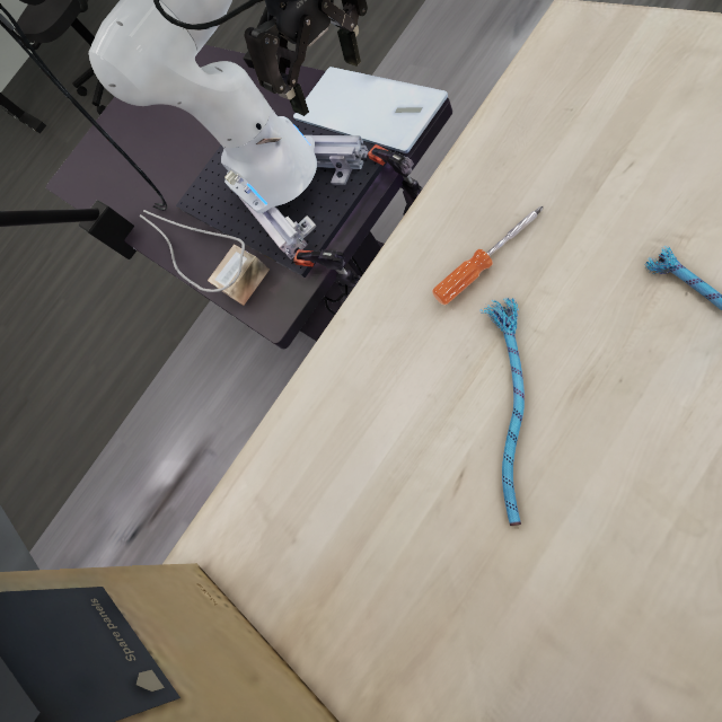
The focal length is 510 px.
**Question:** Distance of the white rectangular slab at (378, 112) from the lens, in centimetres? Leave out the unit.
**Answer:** 105.0

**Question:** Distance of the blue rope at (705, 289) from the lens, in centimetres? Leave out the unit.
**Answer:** 55.6

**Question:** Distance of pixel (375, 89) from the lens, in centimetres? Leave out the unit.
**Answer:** 107.9

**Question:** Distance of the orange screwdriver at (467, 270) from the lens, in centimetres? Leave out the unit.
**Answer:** 66.0

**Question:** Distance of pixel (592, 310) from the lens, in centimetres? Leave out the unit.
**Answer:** 60.9

